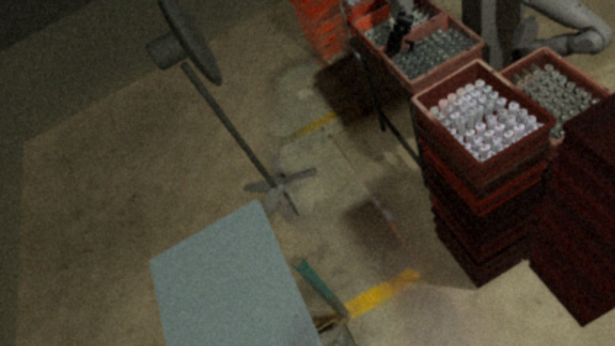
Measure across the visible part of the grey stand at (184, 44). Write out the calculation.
Real size ≈ 27.9 cm
Edge pixels: (156, 64), (202, 33)
Size in the image = sqrt((202 - 156)^2 + (64 - 33)^2) = 55 px
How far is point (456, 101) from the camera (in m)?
1.568
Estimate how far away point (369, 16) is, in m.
2.357
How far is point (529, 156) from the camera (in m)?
1.465
